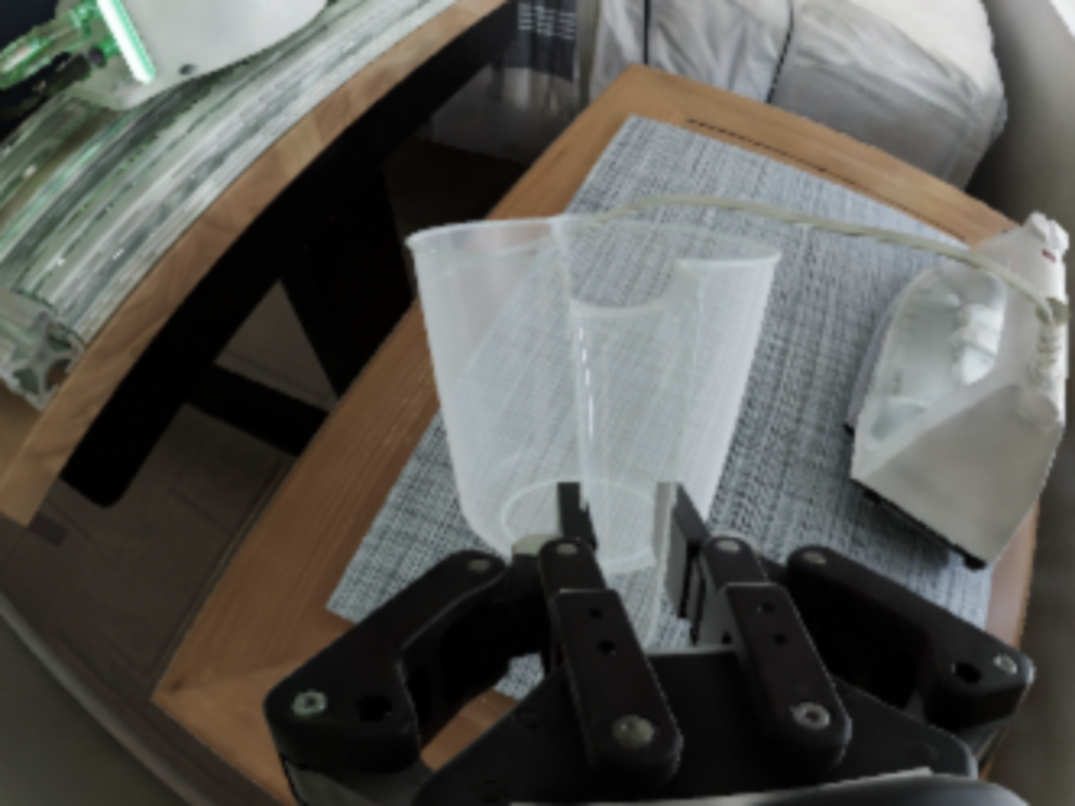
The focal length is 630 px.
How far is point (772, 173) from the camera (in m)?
0.419
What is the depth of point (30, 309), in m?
0.212
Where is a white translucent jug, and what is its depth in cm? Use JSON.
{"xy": [561, 393], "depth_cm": 18.1}
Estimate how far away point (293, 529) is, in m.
0.313
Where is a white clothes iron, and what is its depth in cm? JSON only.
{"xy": [956, 331], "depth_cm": 29.0}
